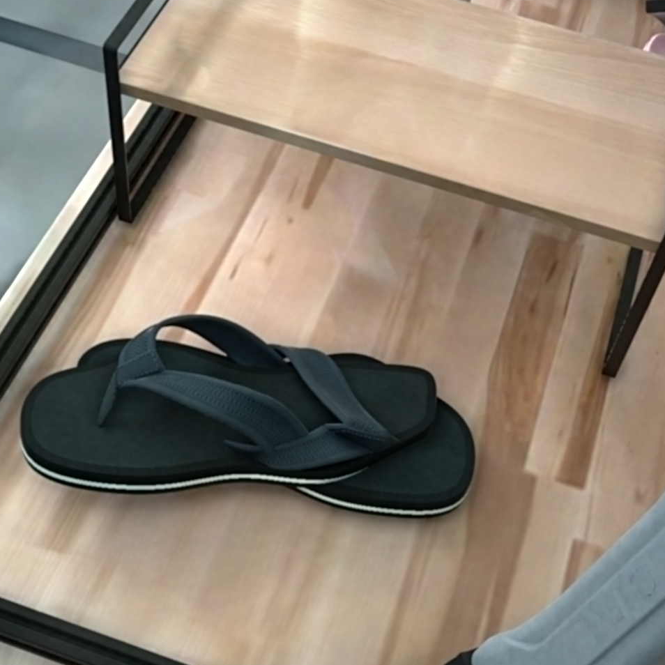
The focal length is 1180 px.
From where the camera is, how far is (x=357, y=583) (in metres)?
0.766

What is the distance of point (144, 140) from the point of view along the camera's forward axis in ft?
3.197

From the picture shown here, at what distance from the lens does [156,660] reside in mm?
703

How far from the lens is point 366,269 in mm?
934

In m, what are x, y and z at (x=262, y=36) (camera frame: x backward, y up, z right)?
(-0.868, 0.218, -0.052)

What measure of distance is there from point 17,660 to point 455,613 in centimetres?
27.5

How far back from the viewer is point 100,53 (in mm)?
2316

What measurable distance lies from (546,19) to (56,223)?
52.8 centimetres

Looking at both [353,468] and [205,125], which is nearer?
[353,468]

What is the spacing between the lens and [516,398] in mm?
868

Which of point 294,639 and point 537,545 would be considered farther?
point 537,545

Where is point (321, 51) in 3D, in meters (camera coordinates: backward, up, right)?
(-0.863, 0.206, -0.008)

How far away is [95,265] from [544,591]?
0.416 meters

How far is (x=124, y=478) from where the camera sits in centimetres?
73.4

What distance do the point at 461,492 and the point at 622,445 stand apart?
0.461 feet

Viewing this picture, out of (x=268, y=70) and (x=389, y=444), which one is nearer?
(x=389, y=444)

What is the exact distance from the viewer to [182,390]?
2.438 feet
